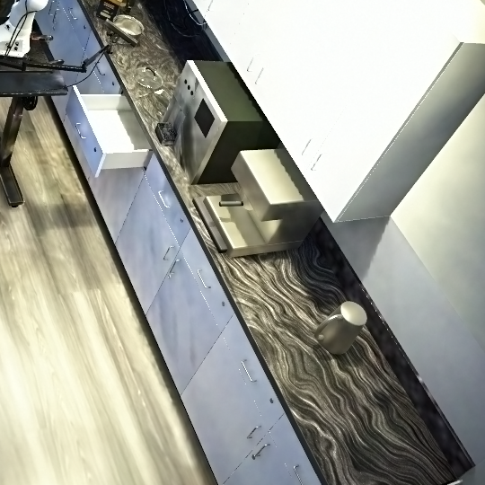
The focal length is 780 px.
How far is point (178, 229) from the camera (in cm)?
369.5
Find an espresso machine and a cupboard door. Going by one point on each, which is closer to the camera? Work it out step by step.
Espresso machine: pixel (277, 197), depth: about 329.1 cm
Cupboard door: pixel (167, 315), depth: about 387.0 cm
Depths: 329.1 < 387.0
Answer: espresso machine
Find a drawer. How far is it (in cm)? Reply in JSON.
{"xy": [179, 233], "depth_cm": 369.1}
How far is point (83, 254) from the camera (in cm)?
433.0
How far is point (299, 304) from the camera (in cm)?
343.0
